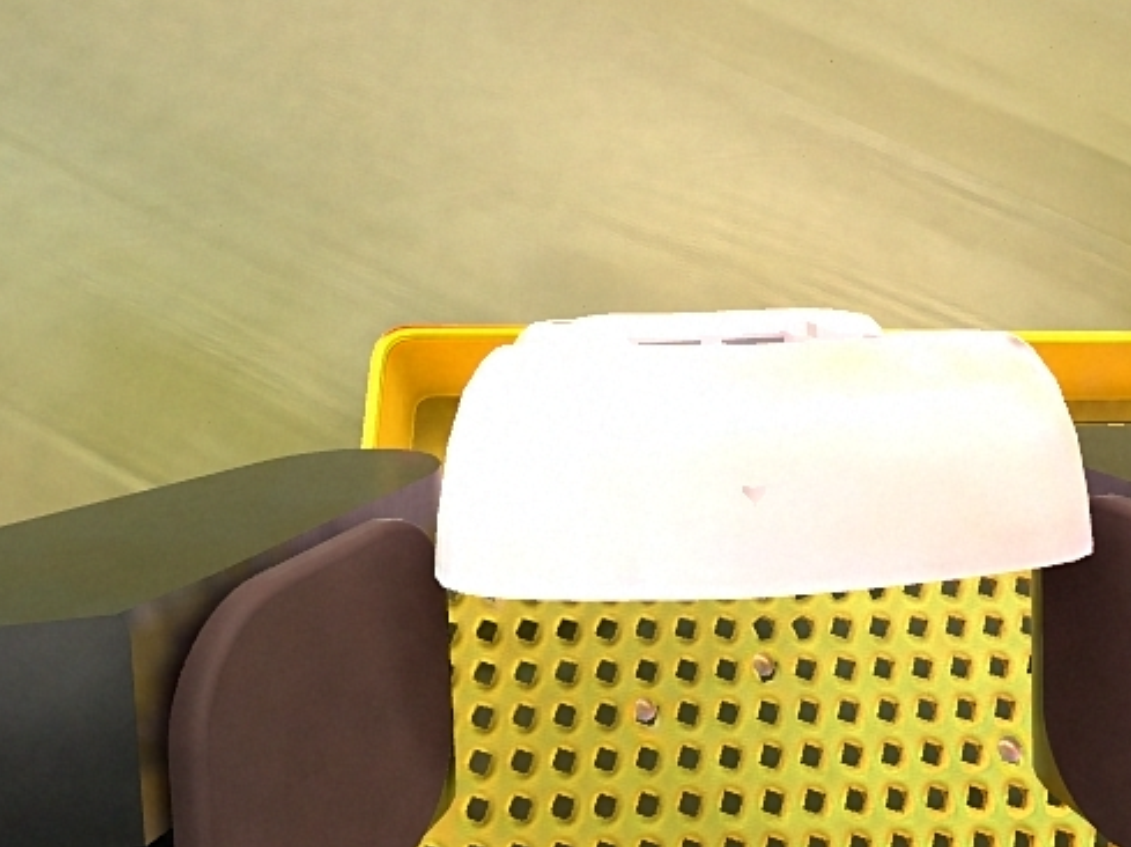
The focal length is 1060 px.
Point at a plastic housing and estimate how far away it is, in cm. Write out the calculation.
Position in the image: (688, 447)
Edge pixels: (446, 454), (1079, 454)
Span in pixels = 1079 - 446 = 633 px
True span: about 4.9 cm
Distance = focal length * true span / span in pixels = 1060 * 4.9 / 633 = 8.2 cm
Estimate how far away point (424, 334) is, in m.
0.178
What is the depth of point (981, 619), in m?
0.194
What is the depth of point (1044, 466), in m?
0.081
